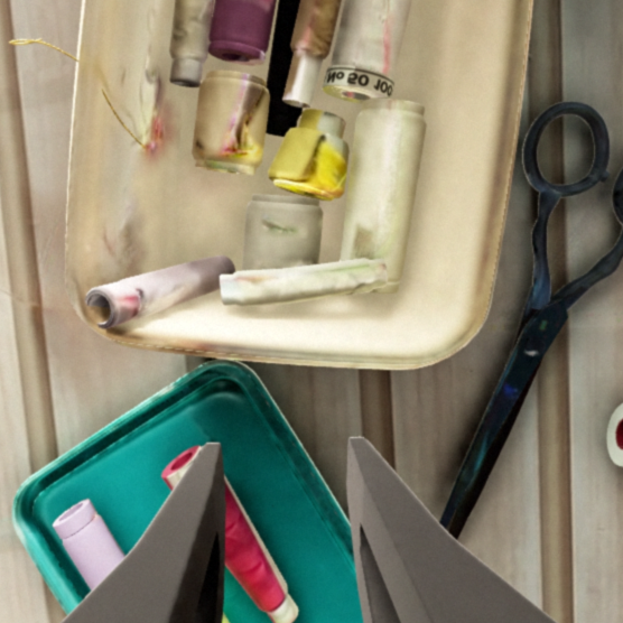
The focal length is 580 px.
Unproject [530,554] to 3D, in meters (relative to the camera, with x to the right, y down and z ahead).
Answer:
(0.072, 0.080, 0.208)

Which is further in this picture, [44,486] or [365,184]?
[44,486]

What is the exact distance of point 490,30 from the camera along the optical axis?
0.132 m

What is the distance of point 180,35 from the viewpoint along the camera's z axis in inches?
6.32

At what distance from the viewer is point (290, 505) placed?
0.193 m

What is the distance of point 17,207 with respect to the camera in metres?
0.182

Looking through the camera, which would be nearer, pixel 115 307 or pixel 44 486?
pixel 115 307

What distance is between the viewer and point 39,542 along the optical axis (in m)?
0.198

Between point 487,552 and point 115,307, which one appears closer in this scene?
point 115,307

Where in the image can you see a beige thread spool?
[229, 119]

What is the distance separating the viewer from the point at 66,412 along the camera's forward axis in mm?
195

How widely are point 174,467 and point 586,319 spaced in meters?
0.138

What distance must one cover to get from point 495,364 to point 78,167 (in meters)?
0.141

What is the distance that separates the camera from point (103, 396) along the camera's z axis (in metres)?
0.195

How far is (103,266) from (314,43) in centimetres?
8.2

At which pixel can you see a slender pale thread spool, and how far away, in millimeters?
(361, 278), 157 millimeters

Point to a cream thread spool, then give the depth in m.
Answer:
(383, 202), 0.164 m

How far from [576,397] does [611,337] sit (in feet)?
0.072

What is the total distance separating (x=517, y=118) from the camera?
12.6cm

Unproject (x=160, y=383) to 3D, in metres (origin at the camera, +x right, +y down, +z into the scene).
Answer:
(-0.051, 0.024, 0.194)
